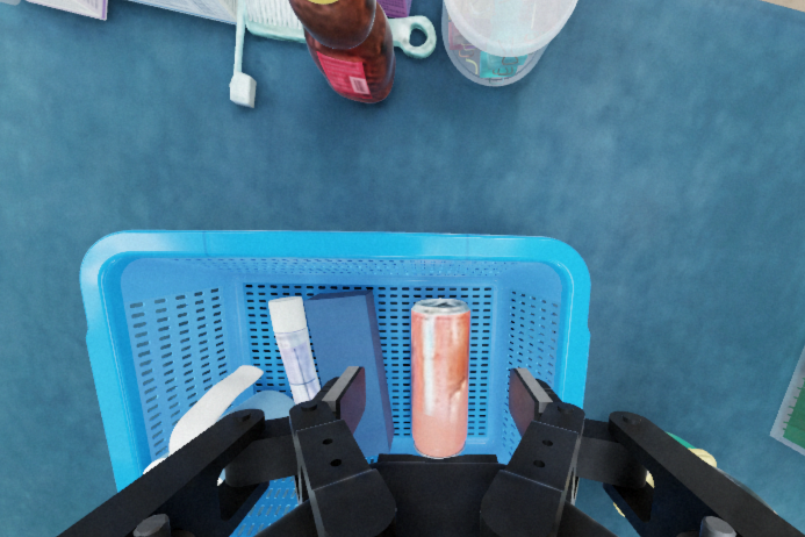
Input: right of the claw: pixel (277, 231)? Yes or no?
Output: no
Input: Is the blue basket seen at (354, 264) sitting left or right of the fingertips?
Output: left
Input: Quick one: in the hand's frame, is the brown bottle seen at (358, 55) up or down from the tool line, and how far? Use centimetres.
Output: up by 19.9
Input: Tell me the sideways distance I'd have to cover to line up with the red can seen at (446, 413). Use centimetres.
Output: right by 0.8
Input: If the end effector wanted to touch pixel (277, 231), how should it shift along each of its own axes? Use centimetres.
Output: left by 10.6, up by 7.6, forward by 7.3
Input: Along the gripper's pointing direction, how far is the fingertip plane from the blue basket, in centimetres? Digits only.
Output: 11.2
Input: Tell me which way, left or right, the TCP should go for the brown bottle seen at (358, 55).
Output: left
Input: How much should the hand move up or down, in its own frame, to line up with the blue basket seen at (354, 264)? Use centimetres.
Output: up by 5.3
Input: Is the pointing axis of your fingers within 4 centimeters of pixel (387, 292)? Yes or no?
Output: no
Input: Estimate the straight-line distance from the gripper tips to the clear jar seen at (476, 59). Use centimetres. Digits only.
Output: 26.2
